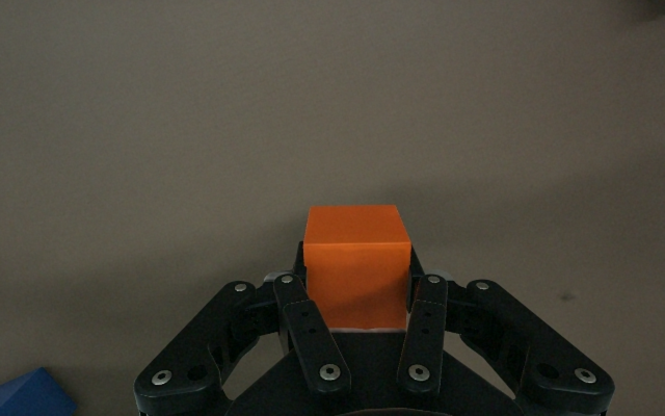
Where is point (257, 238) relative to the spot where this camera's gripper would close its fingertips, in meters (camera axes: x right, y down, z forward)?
(-0.069, -0.002, 0.074)

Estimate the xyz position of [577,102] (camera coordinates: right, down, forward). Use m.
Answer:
(0.165, -0.071, 0.246)

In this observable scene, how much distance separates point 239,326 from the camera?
14.8 centimetres

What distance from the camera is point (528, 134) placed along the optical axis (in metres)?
0.253

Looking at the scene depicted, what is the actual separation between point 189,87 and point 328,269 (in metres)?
0.159

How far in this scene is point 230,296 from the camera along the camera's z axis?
143mm

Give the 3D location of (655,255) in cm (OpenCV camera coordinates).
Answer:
(25.1, 3.7, 28.4)

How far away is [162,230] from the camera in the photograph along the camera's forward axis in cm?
27.4

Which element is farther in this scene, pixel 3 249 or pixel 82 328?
pixel 82 328

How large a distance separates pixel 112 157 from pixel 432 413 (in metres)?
0.264

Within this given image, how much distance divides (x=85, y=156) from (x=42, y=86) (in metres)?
0.050

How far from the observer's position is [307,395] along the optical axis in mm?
103

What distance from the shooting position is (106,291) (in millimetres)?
290

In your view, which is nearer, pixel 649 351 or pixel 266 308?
pixel 266 308

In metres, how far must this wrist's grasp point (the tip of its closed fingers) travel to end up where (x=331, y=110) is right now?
0.102

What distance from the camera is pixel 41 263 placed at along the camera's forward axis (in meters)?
0.281

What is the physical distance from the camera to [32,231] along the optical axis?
0.272 metres

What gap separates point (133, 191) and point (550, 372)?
0.877 feet

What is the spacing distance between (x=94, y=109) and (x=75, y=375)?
0.230 m

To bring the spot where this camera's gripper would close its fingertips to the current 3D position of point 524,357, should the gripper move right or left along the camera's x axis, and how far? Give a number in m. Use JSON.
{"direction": "right", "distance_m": 0.059}

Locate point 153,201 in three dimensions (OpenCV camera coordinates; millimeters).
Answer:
(-131, -5, 267)

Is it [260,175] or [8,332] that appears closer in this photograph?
[260,175]

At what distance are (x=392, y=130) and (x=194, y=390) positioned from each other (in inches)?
7.81

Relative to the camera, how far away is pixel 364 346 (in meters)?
0.121

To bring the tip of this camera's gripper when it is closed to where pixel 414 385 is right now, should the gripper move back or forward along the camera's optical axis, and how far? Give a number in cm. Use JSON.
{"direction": "back", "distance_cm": 10.4}

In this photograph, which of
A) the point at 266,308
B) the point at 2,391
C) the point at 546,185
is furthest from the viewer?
the point at 2,391

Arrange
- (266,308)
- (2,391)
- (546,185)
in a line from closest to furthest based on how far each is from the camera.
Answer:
(266,308)
(546,185)
(2,391)
